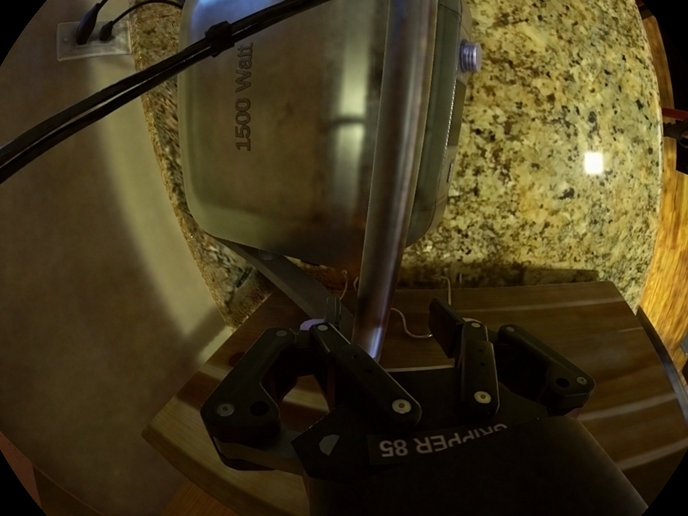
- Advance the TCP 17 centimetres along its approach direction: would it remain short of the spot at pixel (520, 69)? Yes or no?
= no
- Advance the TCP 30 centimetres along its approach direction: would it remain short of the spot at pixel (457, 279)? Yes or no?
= no
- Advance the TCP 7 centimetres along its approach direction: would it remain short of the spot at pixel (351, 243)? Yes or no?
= no
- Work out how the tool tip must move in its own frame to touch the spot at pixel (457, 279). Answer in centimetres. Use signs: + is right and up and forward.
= [12.6, -3.9, 16.0]
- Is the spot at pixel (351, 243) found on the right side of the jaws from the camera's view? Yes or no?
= no
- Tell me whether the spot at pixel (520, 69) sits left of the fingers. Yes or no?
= no
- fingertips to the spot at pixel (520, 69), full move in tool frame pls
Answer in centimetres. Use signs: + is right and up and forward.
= [15.9, 21.4, 7.8]
